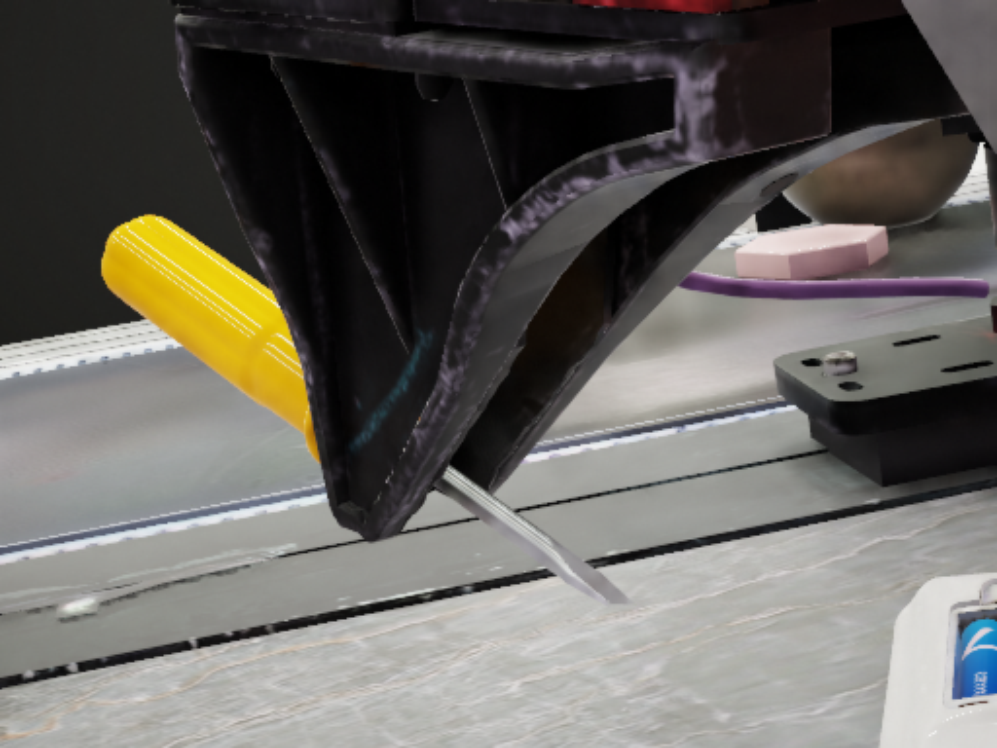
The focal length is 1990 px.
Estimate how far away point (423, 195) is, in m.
0.267
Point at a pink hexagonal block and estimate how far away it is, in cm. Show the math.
Position in the image: (844, 254)
Edge pixels: (736, 264), (887, 241)
Span in pixels = √((887 − 736)² + (264 − 241)²) = 153 px
Physical span ≈ 7.1 cm
Distance = focal length × physical span ÷ span in pixels = 1990 × 7.1 ÷ 153 = 92.3 cm
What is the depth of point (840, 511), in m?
0.556
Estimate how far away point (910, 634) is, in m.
0.408
